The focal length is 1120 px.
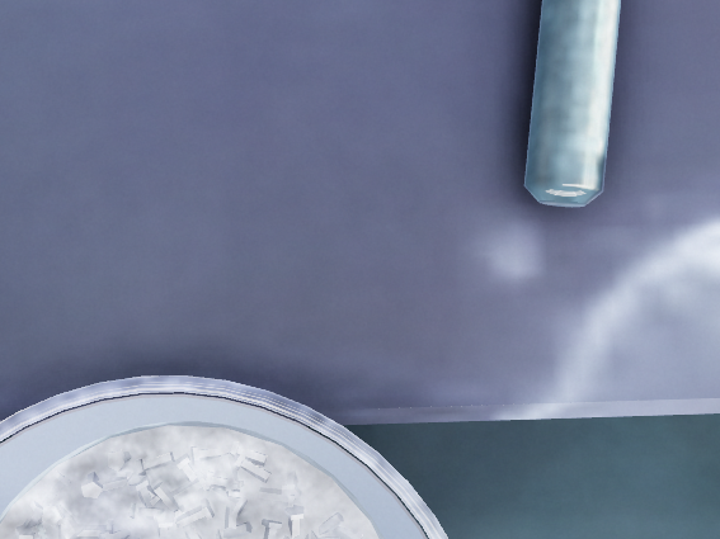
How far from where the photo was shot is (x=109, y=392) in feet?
0.35

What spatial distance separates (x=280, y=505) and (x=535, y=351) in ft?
0.12

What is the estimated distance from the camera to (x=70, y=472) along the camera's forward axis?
126 millimetres

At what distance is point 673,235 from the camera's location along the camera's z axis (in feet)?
0.45

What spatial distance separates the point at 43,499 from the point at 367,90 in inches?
2.40

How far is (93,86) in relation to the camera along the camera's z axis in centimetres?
13.4

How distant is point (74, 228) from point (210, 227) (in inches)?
0.64

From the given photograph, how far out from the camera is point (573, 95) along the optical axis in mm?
128

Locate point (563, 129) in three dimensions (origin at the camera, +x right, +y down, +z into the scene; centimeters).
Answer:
(2.3, -1.6, 12.8)

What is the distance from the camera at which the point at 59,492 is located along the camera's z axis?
12.5cm

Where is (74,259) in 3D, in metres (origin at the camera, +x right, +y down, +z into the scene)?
(-0.034, -0.001, 0.133)

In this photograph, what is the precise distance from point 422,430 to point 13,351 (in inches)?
2.32

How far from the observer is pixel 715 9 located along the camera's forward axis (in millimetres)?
139

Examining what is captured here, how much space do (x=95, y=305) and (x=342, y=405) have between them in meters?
0.03

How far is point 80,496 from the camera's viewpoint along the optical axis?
0.411 feet

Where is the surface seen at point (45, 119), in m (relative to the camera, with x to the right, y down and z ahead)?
(-0.038, -0.018, 0.133)

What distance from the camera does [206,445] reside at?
0.416 feet
